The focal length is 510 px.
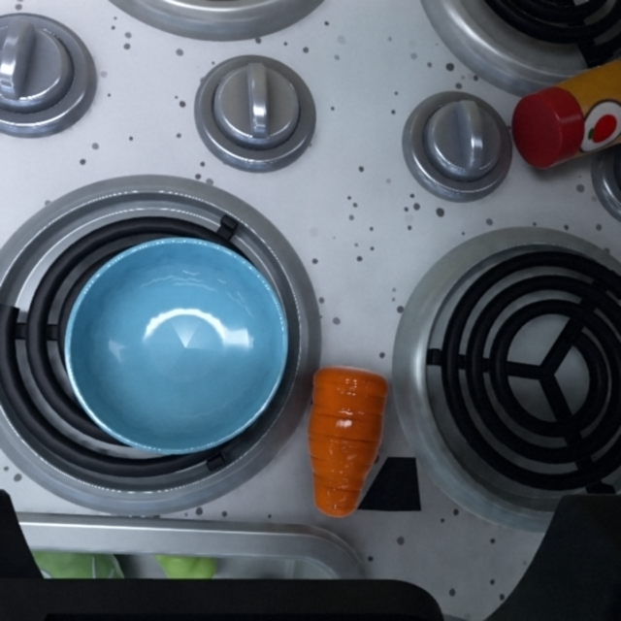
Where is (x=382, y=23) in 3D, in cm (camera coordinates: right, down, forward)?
(3.5, -14.0, 25.1)

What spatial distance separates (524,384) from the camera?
23.4cm

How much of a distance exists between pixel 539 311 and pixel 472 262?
0.118 ft

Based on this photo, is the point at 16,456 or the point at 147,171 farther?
the point at 147,171

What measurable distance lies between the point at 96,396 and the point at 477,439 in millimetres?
149

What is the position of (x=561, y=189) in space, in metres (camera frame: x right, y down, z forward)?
(0.125, -0.060, 0.255)

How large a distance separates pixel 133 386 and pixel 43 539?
0.224ft

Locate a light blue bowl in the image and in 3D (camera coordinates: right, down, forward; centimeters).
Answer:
(177, 343), at (-5.1, 1.2, 19.5)

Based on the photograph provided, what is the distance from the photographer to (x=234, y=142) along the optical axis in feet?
0.741

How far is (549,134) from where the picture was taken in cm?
22.7

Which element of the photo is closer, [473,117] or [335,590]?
[335,590]

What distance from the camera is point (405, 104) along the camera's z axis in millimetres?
248

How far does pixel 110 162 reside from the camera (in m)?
0.221

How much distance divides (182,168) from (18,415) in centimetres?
11.9

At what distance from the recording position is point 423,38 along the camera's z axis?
0.254 metres

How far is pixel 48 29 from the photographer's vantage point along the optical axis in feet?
0.714

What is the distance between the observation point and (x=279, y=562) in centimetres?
27.4
